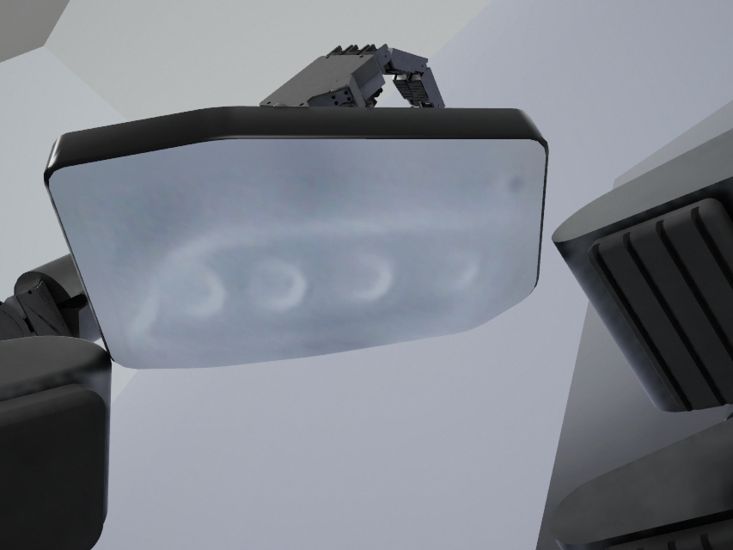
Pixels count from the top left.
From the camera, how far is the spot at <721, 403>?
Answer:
~3.2 in.
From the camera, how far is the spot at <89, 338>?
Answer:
~25.3 in.
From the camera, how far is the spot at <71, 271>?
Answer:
~25.1 in.
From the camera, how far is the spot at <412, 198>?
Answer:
~3.4 in.
